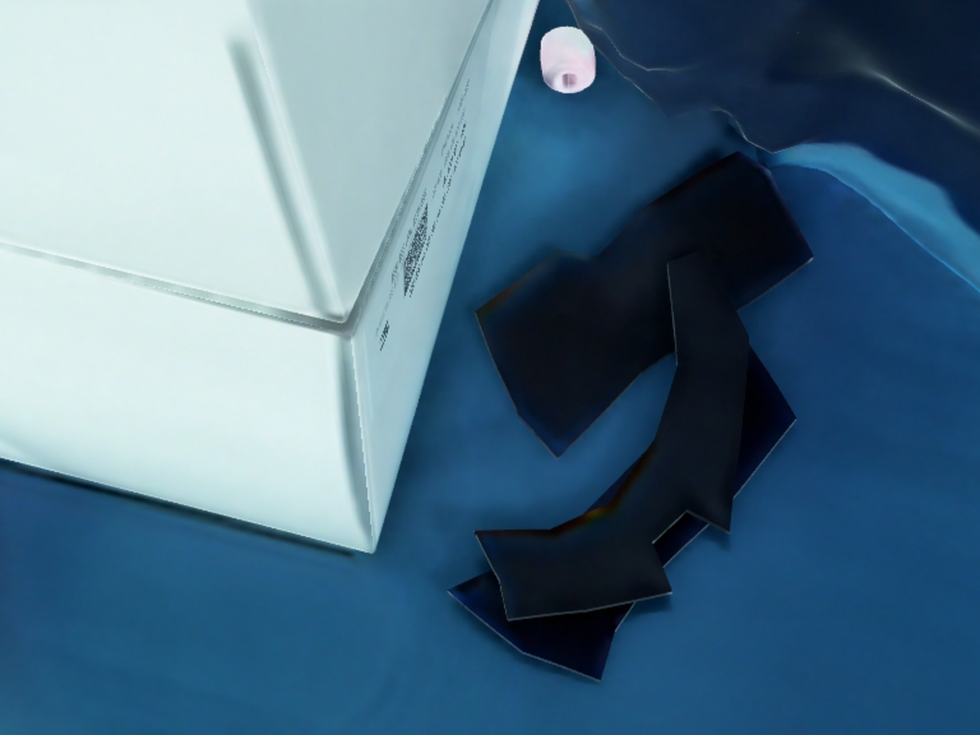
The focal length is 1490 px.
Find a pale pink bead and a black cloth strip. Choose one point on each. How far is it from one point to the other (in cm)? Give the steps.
Pale pink bead: pixel (562, 47), depth ≈ 43.4 cm
Black cloth strip: pixel (613, 315), depth ≈ 41.3 cm
Gap in the image plane ≈ 8.0 cm
Depth gap = 43.4 − 41.3 = 2.1 cm
Straight-line distance = √(gap in the image plane² + depth gap²) = √(8.0² + 2.1²) = 8.3 cm
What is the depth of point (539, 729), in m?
0.37
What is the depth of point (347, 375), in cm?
28.8
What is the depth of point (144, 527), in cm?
39.0
